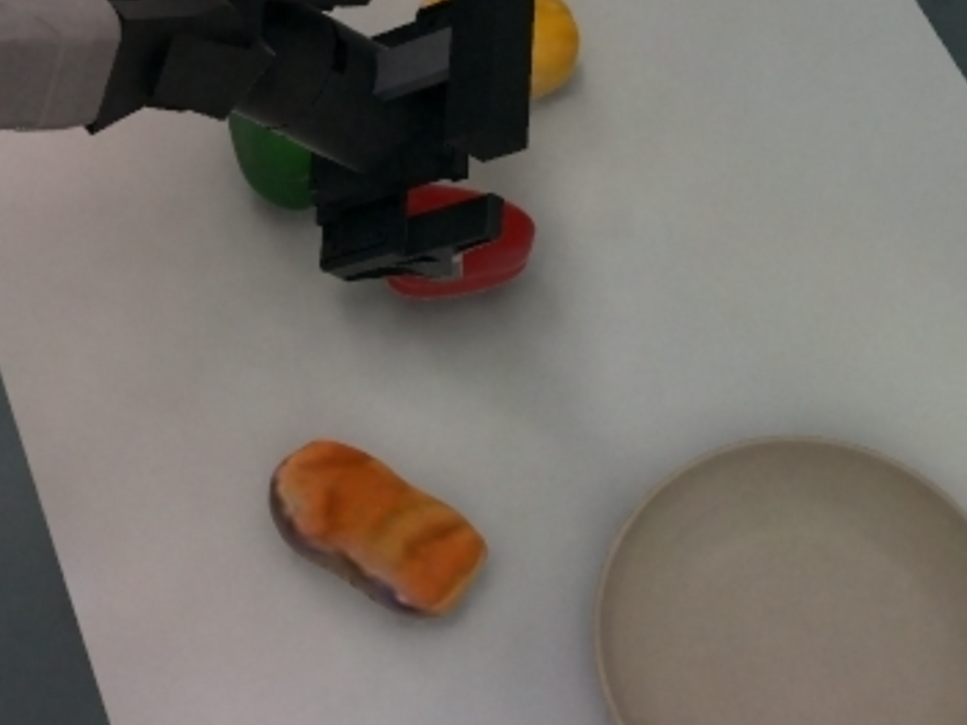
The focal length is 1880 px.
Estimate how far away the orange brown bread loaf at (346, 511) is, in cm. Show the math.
Physical size: about 11.3 cm
Edges: (275, 467), (467, 587)
Size in the image = sqrt((467 - 275)^2 + (587 - 467)^2) = 226 px
Distance from the camera = focal length * physical size / size in the image = 1880 * 11.3 / 226 = 94.0 cm
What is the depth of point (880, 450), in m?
1.030
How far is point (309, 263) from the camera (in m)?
1.032
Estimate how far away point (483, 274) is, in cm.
101.3
